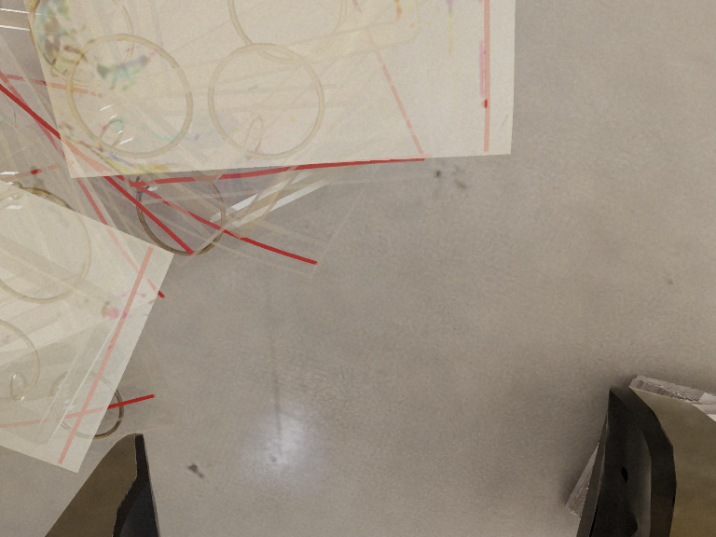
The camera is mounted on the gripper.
**Question:** Left or right: which way must the jaws travel to line up with the spot at (x=572, y=504)?
**Answer:** Right for the spot at (x=572, y=504).

**Question:** Left or right: which way must the jaws travel to line up with the spot at (x=584, y=499)?
**Answer:** Right for the spot at (x=584, y=499).

**Question:** Left or right: which way must the jaws travel to line up with the spot at (x=581, y=475)?
**Answer:** Right for the spot at (x=581, y=475).

**Question:** For this image, determine the depth of the spot at (x=584, y=499). In m, please.
**Answer:** Its depth is about 0.203 m.

**Question:** how far ahead along the gripper direction is the spot at (x=581, y=475)
In m, please.
**Answer:** The spot at (x=581, y=475): 0.056 m.

